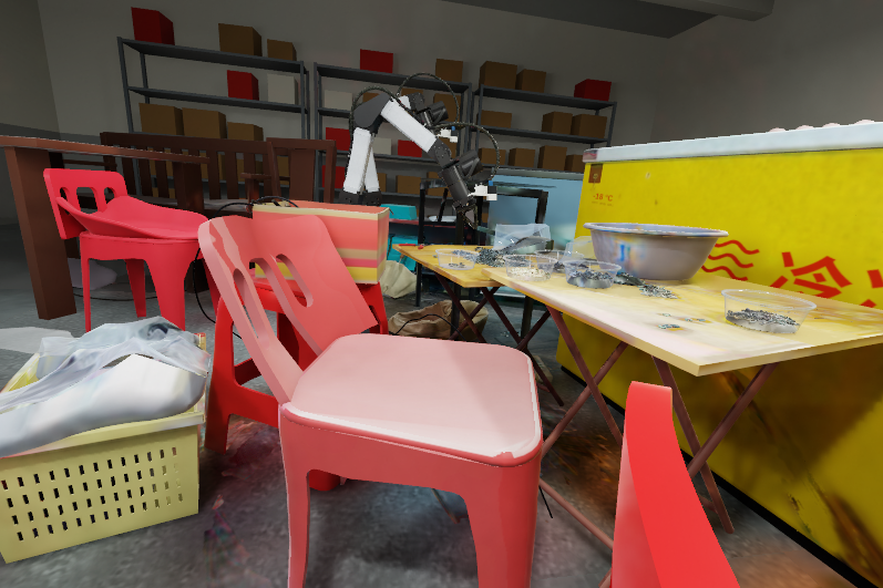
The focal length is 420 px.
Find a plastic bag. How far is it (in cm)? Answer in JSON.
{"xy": [64, 405], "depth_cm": 67.2}
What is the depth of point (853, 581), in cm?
84.8
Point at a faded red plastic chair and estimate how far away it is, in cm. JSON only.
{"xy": [351, 416], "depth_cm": 60.0}
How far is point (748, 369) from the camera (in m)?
1.01
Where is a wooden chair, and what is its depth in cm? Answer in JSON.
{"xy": [305, 152], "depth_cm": 263.1}
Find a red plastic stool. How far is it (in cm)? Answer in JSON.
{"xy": [250, 401], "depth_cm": 102.5}
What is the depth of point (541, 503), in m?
1.00
